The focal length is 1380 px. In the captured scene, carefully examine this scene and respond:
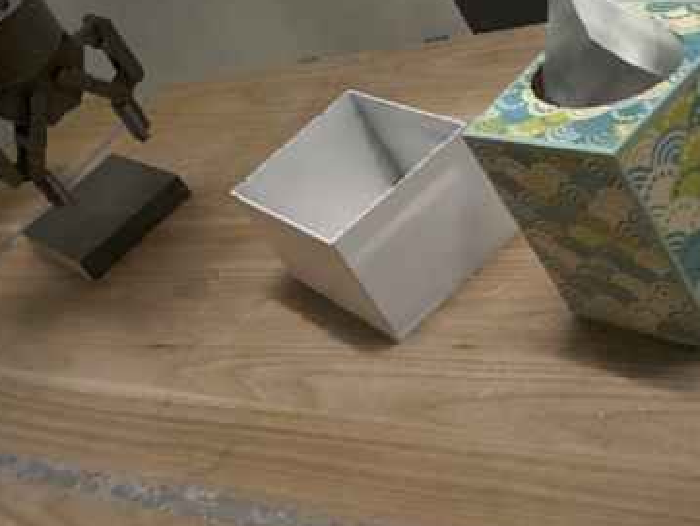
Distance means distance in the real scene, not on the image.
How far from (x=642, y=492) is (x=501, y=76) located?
47.1 cm

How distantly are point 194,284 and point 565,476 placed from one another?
453 millimetres

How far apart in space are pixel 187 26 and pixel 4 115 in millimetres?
755

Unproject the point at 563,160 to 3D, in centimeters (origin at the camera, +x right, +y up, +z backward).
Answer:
(9.8, 4.7, -63.6)

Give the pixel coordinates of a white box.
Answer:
[421,212]

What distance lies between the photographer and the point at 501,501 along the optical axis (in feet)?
2.198

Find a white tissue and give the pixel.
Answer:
(582, 63)

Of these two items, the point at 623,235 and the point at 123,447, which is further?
the point at 123,447

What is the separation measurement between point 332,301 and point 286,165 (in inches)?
4.01

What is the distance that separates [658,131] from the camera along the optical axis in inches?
24.16

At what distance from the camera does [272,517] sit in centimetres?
76.3

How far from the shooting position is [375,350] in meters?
0.836

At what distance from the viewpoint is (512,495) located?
2.193 ft

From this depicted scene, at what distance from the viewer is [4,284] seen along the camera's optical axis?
49.79 inches

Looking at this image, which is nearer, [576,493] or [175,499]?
[576,493]

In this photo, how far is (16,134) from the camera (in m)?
1.051

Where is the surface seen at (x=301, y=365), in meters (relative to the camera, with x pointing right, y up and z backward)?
(-0.031, -0.065, -0.869)

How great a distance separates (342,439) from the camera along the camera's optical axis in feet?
2.571

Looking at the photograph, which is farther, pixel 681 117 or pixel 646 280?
pixel 646 280

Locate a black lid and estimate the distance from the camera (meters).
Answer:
(152, 193), 1.170 meters
